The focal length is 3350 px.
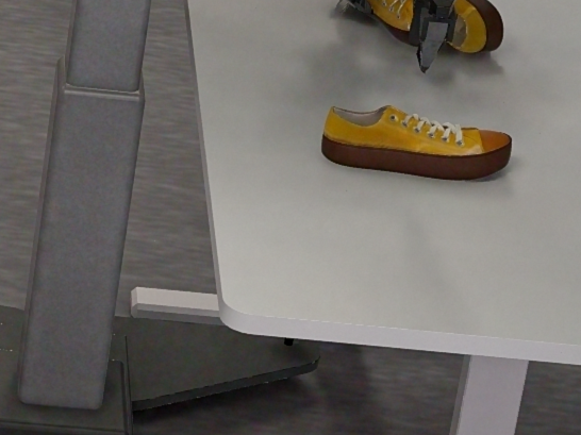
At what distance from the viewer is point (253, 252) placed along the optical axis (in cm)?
387.7

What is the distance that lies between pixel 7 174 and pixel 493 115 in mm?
1582

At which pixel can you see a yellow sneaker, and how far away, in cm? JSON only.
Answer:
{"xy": [434, 148], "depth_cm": 412.5}

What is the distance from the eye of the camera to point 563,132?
432.4 centimetres

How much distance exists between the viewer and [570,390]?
5.32 m

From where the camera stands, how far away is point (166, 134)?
5.98 m

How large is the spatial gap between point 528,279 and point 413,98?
1.655ft

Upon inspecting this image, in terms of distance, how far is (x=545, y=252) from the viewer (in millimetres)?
3991

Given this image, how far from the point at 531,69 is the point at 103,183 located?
0.60 metres

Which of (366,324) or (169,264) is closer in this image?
(366,324)

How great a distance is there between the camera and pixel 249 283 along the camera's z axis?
3.81m

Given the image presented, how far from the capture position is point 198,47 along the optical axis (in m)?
4.40

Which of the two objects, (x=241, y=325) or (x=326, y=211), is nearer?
(x=241, y=325)

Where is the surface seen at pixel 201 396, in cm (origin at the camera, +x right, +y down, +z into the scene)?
(-13.3, 26.9, 503.5)

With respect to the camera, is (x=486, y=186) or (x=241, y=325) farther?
(x=486, y=186)

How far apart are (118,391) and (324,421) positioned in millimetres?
429

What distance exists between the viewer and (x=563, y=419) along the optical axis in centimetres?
522.8

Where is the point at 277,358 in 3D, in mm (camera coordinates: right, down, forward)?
(-20, 217, 5144)
